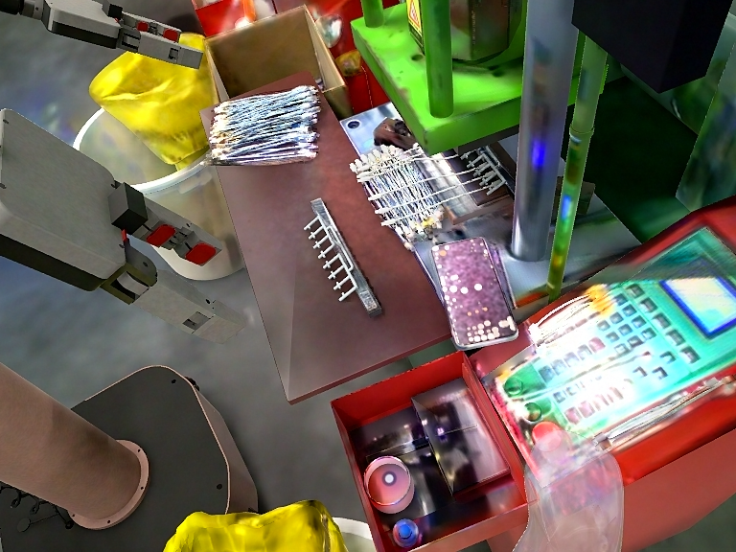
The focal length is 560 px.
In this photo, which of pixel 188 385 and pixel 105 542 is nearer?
pixel 105 542

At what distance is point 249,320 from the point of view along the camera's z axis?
1.747m

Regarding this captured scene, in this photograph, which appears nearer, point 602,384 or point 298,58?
point 602,384

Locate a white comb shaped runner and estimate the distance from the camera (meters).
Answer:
(339, 243), 0.787 meters

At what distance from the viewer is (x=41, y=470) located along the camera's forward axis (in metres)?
0.978

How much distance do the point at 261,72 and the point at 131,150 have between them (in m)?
0.595

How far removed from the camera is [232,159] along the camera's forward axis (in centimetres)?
97.8

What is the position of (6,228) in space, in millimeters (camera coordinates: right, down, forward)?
(-269, -35, 414)

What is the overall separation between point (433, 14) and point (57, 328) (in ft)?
5.844

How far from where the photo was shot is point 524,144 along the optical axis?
59.8 centimetres

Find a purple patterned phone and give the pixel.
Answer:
(466, 295)

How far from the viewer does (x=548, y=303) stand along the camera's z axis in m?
0.729

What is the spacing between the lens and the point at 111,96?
5.044 feet

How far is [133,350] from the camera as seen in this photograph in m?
1.752

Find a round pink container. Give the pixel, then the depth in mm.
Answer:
[392, 481], 703 mm

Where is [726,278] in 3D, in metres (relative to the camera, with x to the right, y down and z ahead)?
(0.390, 0.003, 0.606)

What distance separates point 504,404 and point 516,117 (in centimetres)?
34.4

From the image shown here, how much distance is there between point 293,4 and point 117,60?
0.548 m

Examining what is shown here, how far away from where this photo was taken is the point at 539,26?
0.487 meters

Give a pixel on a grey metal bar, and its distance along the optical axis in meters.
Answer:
(364, 298), 0.741 meters
